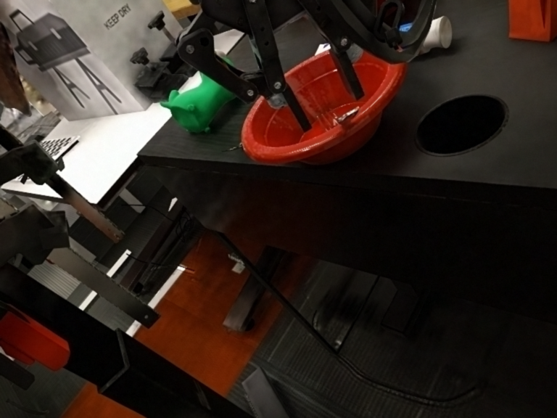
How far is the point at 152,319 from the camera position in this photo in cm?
44.3

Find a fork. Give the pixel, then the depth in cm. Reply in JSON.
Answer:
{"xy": [340, 120], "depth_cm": 30.4}

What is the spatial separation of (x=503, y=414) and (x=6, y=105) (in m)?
1.430

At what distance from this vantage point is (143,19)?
1134 millimetres

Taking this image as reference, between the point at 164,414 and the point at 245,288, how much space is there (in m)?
0.775

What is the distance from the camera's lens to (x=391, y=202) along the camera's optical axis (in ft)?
1.311

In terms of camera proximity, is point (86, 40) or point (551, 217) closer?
point (551, 217)

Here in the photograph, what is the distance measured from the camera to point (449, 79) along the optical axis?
415mm

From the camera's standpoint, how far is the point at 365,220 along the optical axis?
45.4 centimetres

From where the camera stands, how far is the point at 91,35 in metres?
1.046

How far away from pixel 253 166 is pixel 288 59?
0.758 feet

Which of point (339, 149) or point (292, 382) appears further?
point (292, 382)

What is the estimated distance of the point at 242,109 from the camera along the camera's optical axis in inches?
24.35

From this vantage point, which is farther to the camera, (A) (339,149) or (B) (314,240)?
(B) (314,240)

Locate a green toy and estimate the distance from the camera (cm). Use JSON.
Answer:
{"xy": [213, 96], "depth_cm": 60.9}

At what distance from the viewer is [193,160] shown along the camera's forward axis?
1.967ft

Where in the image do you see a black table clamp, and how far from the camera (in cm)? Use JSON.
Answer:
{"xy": [162, 85], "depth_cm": 114.5}

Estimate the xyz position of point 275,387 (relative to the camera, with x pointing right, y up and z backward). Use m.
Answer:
(-0.007, -0.478, -1.165)

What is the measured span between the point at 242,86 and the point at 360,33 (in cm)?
17.4

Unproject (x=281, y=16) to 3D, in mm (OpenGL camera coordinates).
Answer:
(2, 118, -267)
